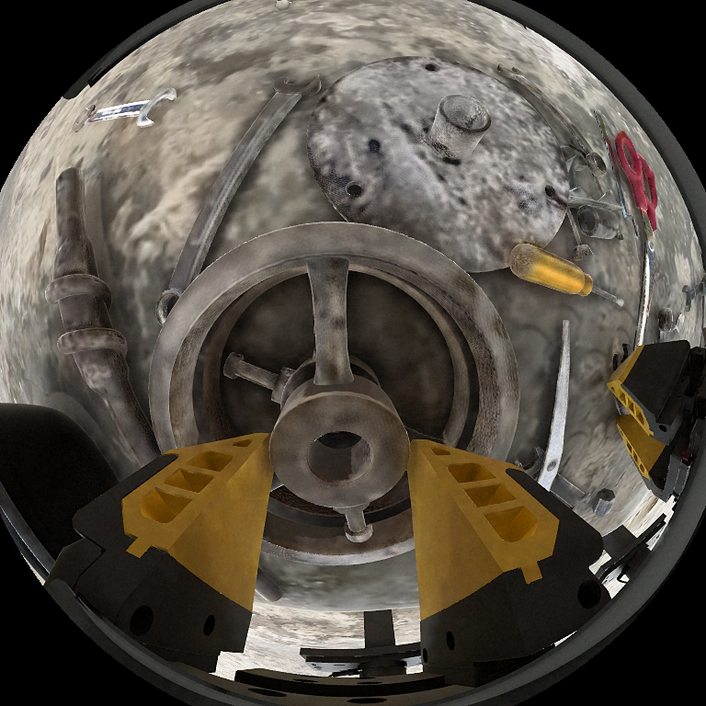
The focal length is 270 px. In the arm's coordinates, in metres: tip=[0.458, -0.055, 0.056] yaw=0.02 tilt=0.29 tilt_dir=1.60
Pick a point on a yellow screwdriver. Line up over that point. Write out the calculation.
Yellow screwdriver: at (562, 270)
Going straight down, the gripper lands at: (343, 405)
Gap right in the picture ≈ 0.108 m
Gap up in the picture ≈ 0.077 m
Picture right, in the arm's axes = (cos(yaw), sin(yaw)) = (cos(0.02), sin(0.02)) = (1.000, 0.020)
Picture up, in the arm's axes = (-sin(yaw), cos(yaw)) = (-0.020, 1.000)
Move = gap right × picture right + gap up × picture up = 0.108 × (1.000, 0.020) + 0.077 × (-0.020, 1.000) = (0.106, 0.079) m
New position = tip + move = (0.458, -0.055) + (0.106, 0.079) = (0.564, 0.024) m
Distance to move = √(0.106² + 0.079²) = 0.132 m
Lined up before moving (within 0.02 m)? 0.132 ≥ 0.02, so no
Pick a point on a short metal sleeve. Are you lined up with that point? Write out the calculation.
Short metal sleeve: at (599, 217)
Going straight down, the gripper lands at: (343, 405)
Gap right in the picture ≈ 0.151 m
Gap up in the picture ≈ 0.120 m
Picture right, in the arm's axes = (cos(yaw), sin(yaw)) = (cos(0.02), sin(0.02)) = (1.000, 0.020)
Picture up, in the arm's axes = (-sin(yaw), cos(yaw)) = (-0.020, 1.000)
Move = gap right × picture right + gap up × picture up = 0.151 × (1.000, 0.020) + 0.120 × (-0.020, 1.000) = (0.149, 0.123) m
New position = tip + move = (0.458, -0.055) + (0.149, 0.123) = (0.607, 0.068) m
Distance to move = √(0.149² + 0.123²) = 0.193 m
Lined up (within 0.02 m)? 0.193 ≥ 0.02, so no
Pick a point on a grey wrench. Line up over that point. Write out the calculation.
Grey wrench: at (266, 120)
Going straight down, the gripper lands at: (343, 405)
Gap right in the picture ≈ -0.049 m
Gap up in the picture ≈ 0.156 m
Picture right, in the arm's axes = (cos(yaw), sin(yaw)) = (cos(0.02), sin(0.02)) = (1.000, 0.020)
Picture up, in the arm's axes = (-sin(yaw), cos(yaw)) = (-0.020, 1.000)
Move = gap right × picture right + gap up × picture up = -0.049 × (1.000, 0.020) + 0.156 × (-0.020, 1.000) = (-0.052, 0.155) m
New position = tip + move = (0.458, -0.055) + (-0.052, 0.155) = (0.406, 0.100) m
Distance to move = √((-0.052)² + 0.155²) = 0.163 m
Lined up before moving (within 0.02 m)? 0.163 ≥ 0.02, so no
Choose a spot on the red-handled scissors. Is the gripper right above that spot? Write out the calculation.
Red-handled scissors: at (645, 307)
Going straight down, the gripper lands at: (343, 405)
Gap right in the picture ≈ 0.242 m
Gap up in the picture ≈ 0.074 m
Picture right, in the arm's axes = (cos(yaw), sin(yaw)) = (cos(0.02), sin(0.02)) = (1.000, 0.020)
Picture up, in the arm's axes = (-sin(yaw), cos(yaw)) = (-0.020, 1.000)
Move = gap right × picture right + gap up × picture up = 0.242 × (1.000, 0.020) + 0.074 × (-0.020, 1.000) = (0.241, 0.079) m
New position = tip + move = (0.458, -0.055) + (0.241, 0.079) = (0.699, 0.024) m
Distance to move = √(0.241² + 0.079²) = 0.254 m
Lined up (within 0.02 m)? 0.254 ≥ 0.02, so no
